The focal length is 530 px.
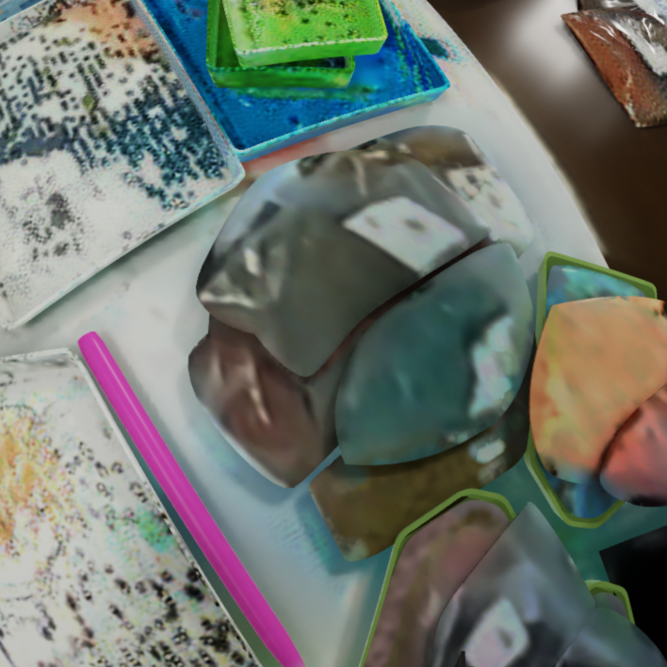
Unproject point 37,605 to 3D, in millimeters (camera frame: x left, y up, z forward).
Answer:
(85, -77, 122)

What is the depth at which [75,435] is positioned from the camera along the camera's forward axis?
0.437 ft

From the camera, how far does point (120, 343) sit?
0.143 metres

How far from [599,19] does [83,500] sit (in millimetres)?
264

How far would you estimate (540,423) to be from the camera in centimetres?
13.8

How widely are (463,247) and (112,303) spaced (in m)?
0.101

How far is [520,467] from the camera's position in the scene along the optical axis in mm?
149

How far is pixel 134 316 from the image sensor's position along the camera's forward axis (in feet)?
0.474

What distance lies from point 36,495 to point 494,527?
5.07 inches

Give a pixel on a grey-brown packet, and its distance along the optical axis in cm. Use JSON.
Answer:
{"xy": [330, 235], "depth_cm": 14.3}

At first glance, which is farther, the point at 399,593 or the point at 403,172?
the point at 403,172

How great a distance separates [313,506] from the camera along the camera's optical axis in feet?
0.459

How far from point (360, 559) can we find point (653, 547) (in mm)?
95

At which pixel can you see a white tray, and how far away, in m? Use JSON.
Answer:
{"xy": [107, 141], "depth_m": 0.151}

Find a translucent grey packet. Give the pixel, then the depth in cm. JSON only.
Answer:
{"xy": [499, 625], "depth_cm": 12.5}

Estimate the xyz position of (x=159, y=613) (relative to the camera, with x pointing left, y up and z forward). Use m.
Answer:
(0.047, -0.077, 0.126)

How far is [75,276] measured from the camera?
5.58 inches

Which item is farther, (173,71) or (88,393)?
(173,71)

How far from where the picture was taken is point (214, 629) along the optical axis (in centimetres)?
12.7
